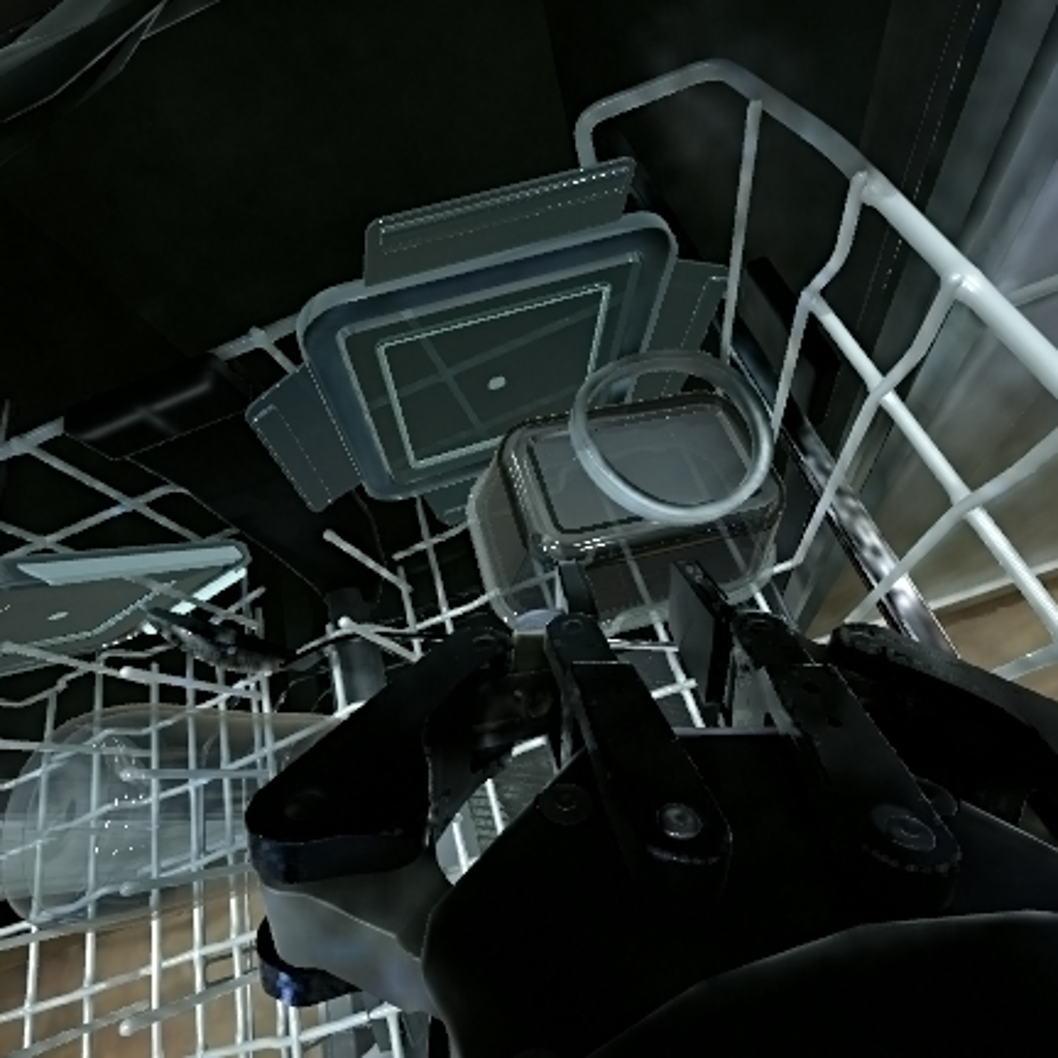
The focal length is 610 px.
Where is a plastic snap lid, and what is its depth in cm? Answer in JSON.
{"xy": [449, 388], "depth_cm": 26.7}
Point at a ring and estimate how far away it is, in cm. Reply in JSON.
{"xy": [731, 388], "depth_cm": 28.3}
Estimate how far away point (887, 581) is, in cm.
21.3
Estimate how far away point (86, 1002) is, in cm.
29.4
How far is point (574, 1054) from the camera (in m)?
0.054
